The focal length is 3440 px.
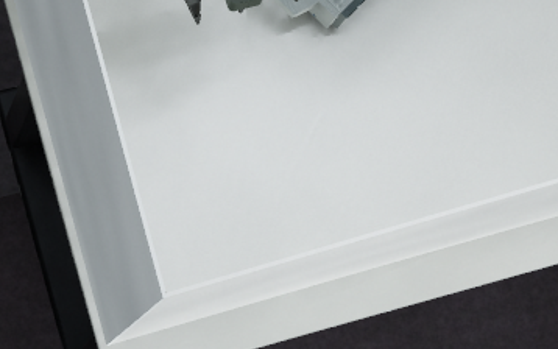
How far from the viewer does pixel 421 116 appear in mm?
4694

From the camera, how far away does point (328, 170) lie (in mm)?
4662

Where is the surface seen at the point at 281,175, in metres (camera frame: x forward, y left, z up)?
(4.651, -0.003, -0.001)

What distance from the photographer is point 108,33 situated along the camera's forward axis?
464.7cm

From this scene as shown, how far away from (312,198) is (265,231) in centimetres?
7.9

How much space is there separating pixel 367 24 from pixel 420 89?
0.378 ft

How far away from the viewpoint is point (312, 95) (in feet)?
15.340

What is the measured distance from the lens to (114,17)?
15.262 ft

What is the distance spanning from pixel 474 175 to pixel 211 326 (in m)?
0.420

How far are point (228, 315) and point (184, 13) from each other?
416mm

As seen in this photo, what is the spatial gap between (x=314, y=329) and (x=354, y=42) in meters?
0.399

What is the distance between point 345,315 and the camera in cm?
463.3

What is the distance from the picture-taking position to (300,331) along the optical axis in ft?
15.158

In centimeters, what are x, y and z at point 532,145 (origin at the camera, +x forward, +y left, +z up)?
(471.1, -34.6, 3.9)

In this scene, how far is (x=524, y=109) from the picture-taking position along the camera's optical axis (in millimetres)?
4717

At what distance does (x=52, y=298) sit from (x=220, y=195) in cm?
73.7

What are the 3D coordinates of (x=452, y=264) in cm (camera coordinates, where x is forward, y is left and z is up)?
(466.7, -23.6, -12.2)

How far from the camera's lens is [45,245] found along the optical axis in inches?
209.07
